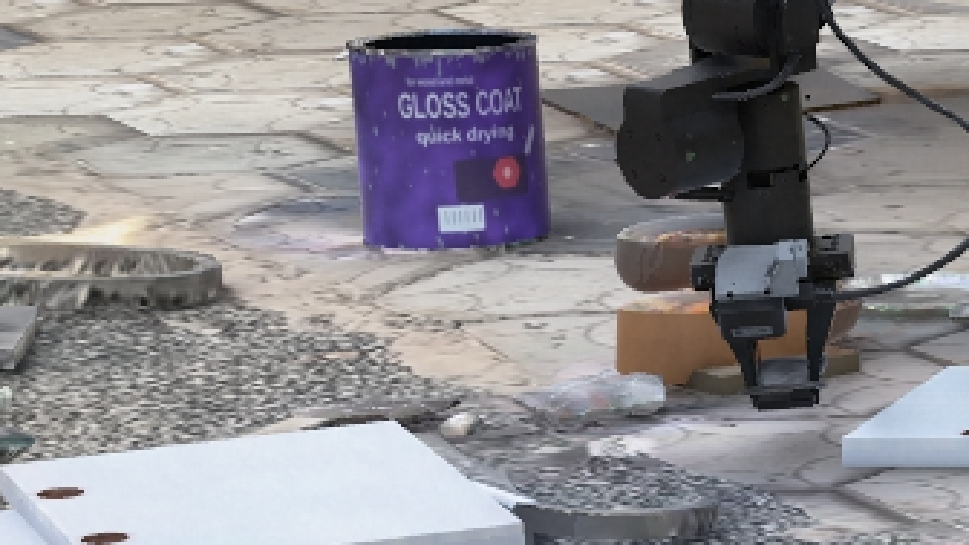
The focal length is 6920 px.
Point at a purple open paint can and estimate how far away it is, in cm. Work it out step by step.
Pixel: (439, 116)
Edge pixels: (357, 148), (544, 134)
Apparent span = √((544 − 357)² + (148 − 134)²) = 188 px
Physical span ≈ 14.0 cm
Distance from the camera = focal length × physical span ÷ apparent span = 6920 × 14.0 ÷ 188 = 515.3 cm
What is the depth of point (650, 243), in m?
4.642
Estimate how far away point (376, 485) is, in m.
4.188
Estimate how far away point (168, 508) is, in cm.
415.5
